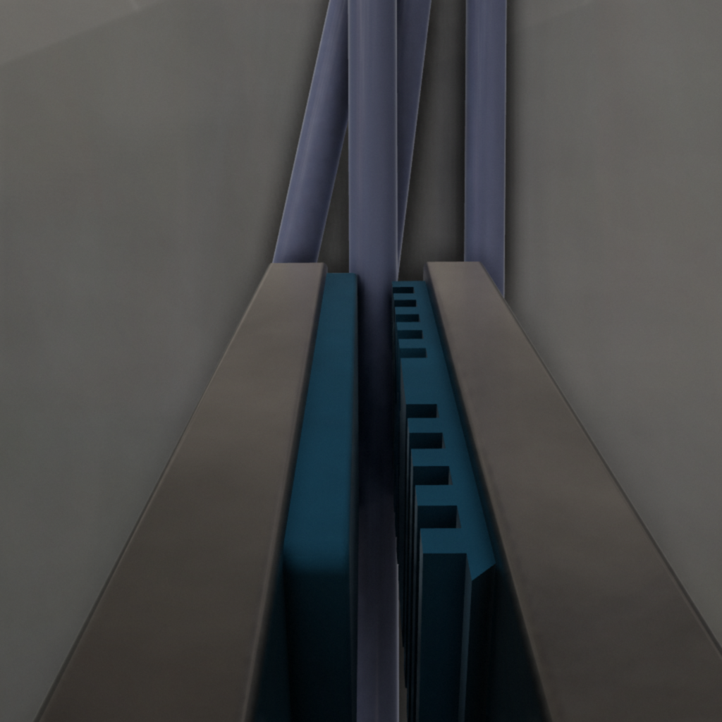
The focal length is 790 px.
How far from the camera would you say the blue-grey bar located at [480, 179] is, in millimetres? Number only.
93
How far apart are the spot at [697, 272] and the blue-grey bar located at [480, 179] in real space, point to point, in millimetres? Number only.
30
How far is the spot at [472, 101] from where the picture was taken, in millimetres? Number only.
94
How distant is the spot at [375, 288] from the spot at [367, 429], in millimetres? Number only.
14
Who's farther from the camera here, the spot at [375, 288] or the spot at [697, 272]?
spot at [697, 272]
